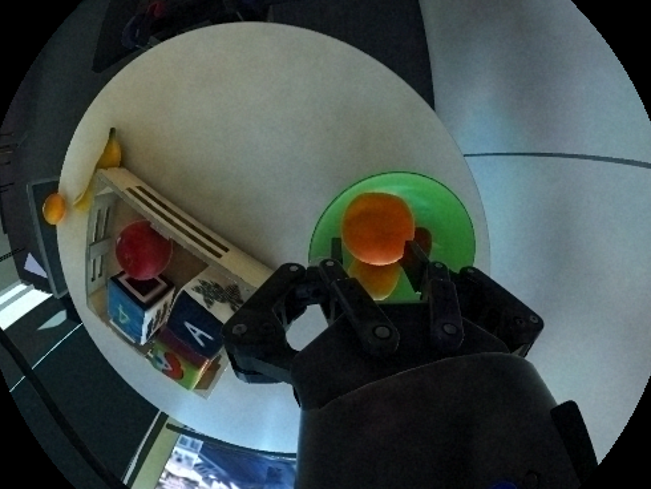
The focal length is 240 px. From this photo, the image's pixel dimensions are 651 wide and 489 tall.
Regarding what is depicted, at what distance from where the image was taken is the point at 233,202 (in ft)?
0.897

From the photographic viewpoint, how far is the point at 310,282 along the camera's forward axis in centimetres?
11.8

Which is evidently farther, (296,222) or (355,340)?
(296,222)

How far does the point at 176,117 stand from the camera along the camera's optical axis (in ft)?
0.786

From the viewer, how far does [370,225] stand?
193 millimetres

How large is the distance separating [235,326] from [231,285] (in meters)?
0.226

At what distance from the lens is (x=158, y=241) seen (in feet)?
0.793

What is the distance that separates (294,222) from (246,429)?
530 mm

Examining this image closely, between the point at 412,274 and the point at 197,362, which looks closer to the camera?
the point at 412,274

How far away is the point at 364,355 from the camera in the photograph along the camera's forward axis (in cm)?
7.1

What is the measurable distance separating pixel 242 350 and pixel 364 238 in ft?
0.467

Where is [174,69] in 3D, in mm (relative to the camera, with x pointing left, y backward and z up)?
(203, -217, 237)

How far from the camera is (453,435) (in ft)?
0.082

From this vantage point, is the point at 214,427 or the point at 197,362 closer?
the point at 197,362

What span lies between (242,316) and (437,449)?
0.077m

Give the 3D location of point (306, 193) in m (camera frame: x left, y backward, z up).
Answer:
(0.022, -0.267, 0.058)

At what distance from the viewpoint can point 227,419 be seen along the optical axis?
431mm
